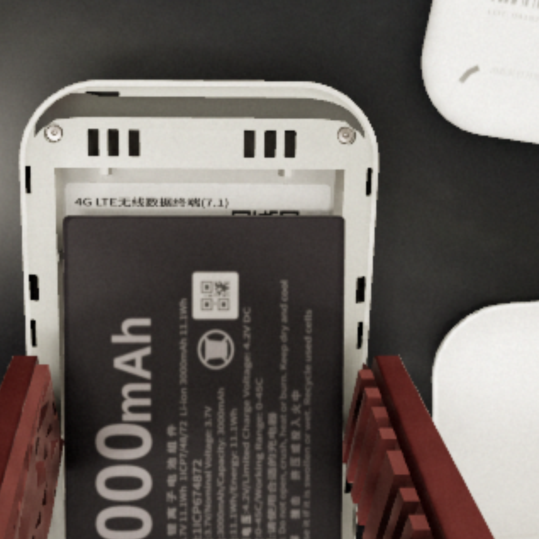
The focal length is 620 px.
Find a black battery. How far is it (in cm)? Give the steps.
Pixel: (148, 522)
Edge pixels: (64, 431), (341, 431)
Span in the image = 341 - 64 = 277 px
Actual span ≈ 4.8 cm
Depth = focal length × actual span / span in the image = 620 × 4.8 / 277 = 10.7 cm
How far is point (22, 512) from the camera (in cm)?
8.2
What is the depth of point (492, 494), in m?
0.13
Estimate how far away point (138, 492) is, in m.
0.11
